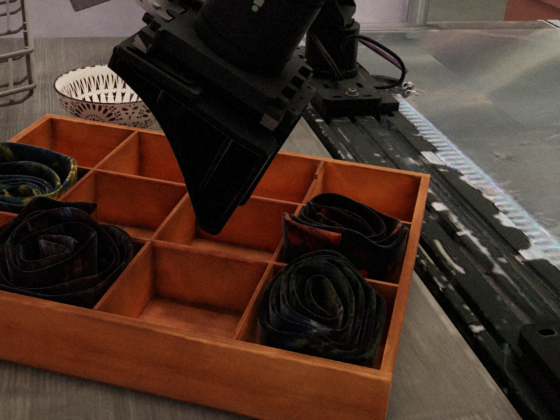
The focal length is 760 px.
(1) Please report the distance between the lens and the spot at 184,275. (Unit: cm) Roughly is fine.
Solution: 52
(2) depth from camera for the grey dish rack near 27,40
(Unit: cm) Roughly is fine.
Solution: 76
(3) From this vantage point, how far off is the spot at 215,393 (cm)? Roughly is fine.
Solution: 44
(4) Measure how far the spot at 68,211 and the grey dish rack near 27,40 are from each other. (Unit: cm) Roughly is fine.
Solution: 34
(5) Could you tell me how far apart the spot at 7,332 and the spot at 345,242 really are (cm)? Roughly is fine.
Solution: 22
(6) Between the spot at 345,242 and the spot at 394,132, which is further from where the shot was taken?
Solution: spot at 394,132
(7) the depth at the spot at 459,58 (cm)? Roughly is fine.
Solution: 109
